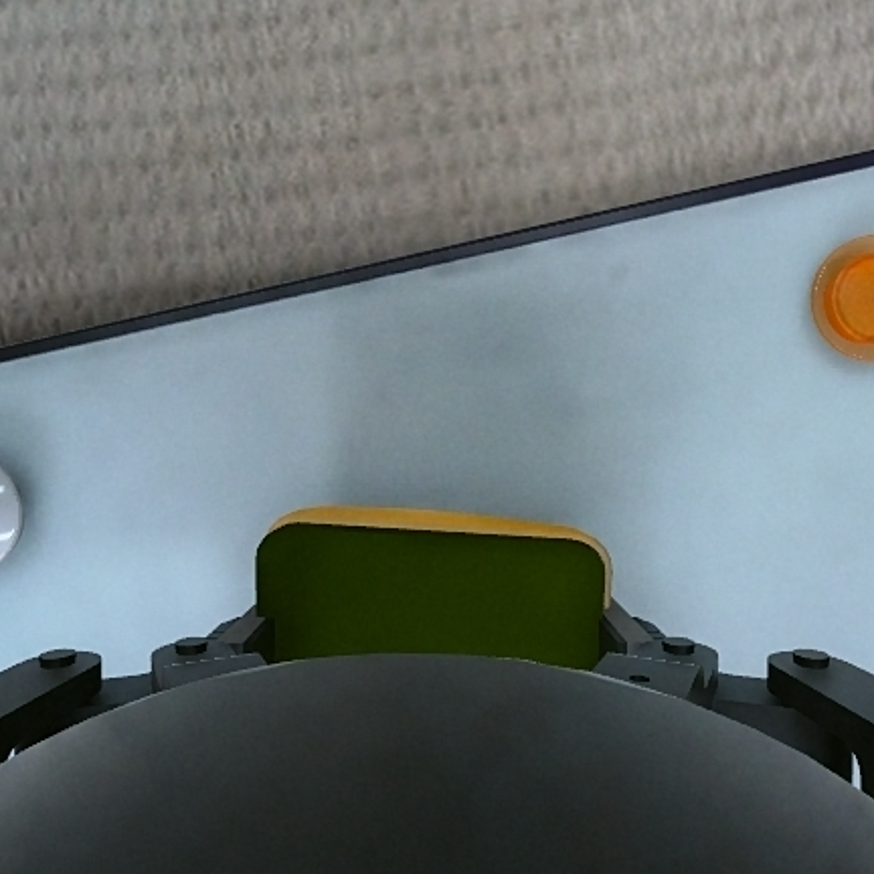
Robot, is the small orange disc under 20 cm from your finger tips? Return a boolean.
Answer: True
